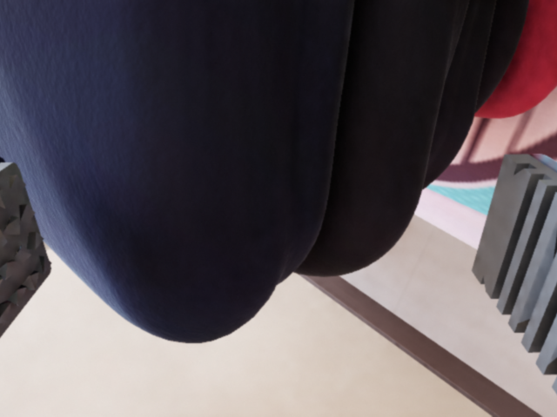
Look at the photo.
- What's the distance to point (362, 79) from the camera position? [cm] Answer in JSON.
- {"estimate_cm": 7.9}
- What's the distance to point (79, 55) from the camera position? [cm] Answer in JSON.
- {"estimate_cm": 6.0}
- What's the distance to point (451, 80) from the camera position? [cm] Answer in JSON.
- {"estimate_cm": 11.0}
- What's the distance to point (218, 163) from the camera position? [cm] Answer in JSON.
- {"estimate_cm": 6.2}
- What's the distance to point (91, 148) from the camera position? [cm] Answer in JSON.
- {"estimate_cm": 6.6}
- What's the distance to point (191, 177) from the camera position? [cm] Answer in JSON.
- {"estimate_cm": 6.2}
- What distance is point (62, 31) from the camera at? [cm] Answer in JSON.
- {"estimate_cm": 6.1}
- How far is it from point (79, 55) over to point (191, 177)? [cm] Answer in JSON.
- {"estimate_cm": 2.4}
